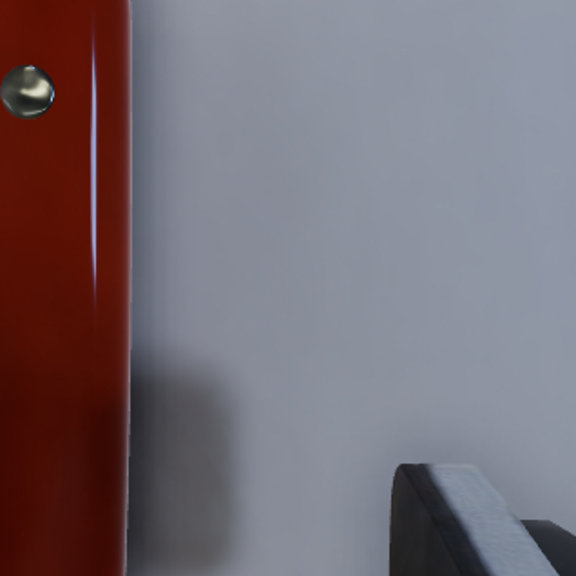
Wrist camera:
Input: Is distance camera to point 136,160 smaller than 20 centimetres?
Output: yes
Input: Guess how far point 290,303 is from the lens. Report lengths in centimeters.
Output: Looks like 13.5 centimetres.
Input: Where along the depth axis is the fork at 26,303, counting from the camera, in centimeters?
Output: Looks like 11.9 centimetres.
Input: Camera-to-point 145,89 range, in centimeters?
Output: Somewhere near 13.0 centimetres.
Input: Distance of point 212,17 from the lens, in centimeters?
Output: 13.0 centimetres.
Input: Could you estimate how far point 247,325 is from the camera, in centimeters?
Output: It's about 13.5 centimetres away.
Input: Let me know the depth of point 395,218. Report lengths in centimeters.
Output: About 13.5 centimetres.
Input: Say the depth of point 488,421. Report lengths in centimeters.
Output: About 14.0 centimetres from the camera.
